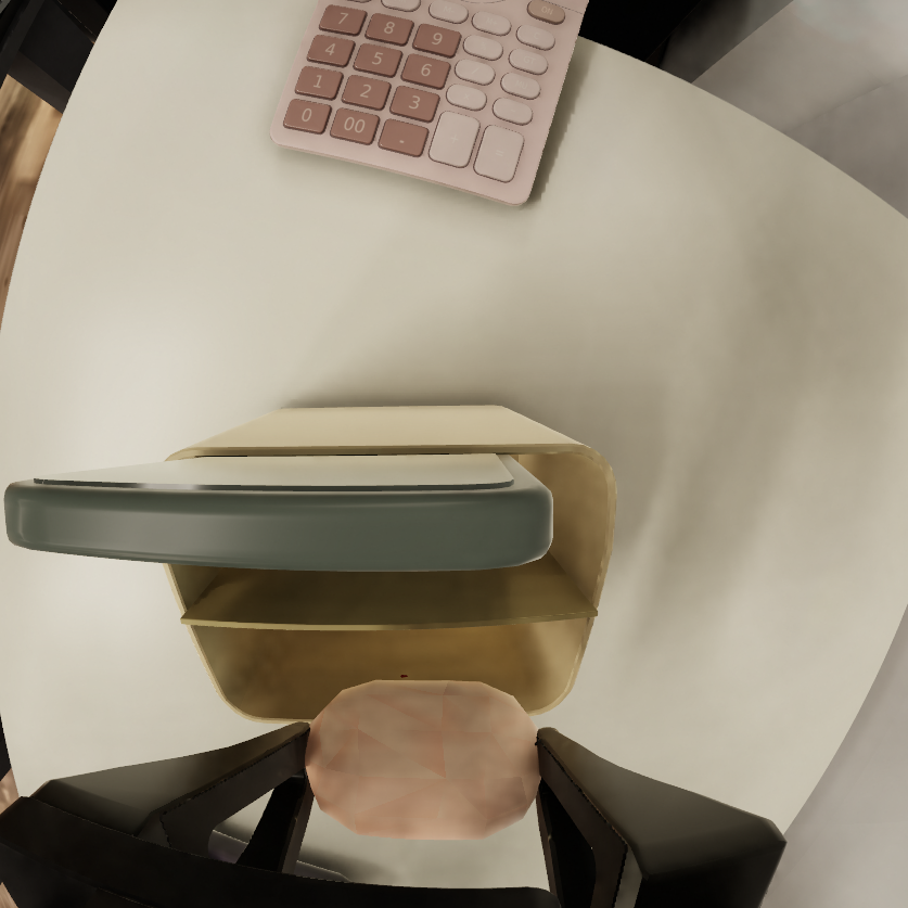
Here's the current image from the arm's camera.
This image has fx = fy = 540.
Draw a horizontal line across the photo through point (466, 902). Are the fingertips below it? no
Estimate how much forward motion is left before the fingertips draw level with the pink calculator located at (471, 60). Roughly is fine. roughly 4 inches
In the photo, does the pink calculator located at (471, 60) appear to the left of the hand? no
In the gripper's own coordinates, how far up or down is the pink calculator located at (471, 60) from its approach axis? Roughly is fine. 9 inches up
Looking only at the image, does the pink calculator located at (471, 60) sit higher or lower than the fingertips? higher
